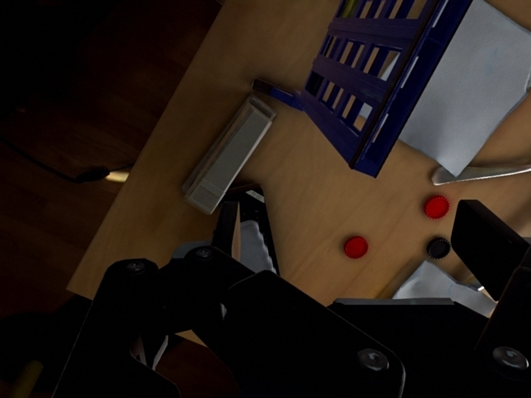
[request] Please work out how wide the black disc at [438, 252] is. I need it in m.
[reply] 0.032 meters
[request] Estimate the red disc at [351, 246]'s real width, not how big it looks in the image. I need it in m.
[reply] 0.032 meters
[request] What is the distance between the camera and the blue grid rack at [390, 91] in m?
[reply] 0.214 meters
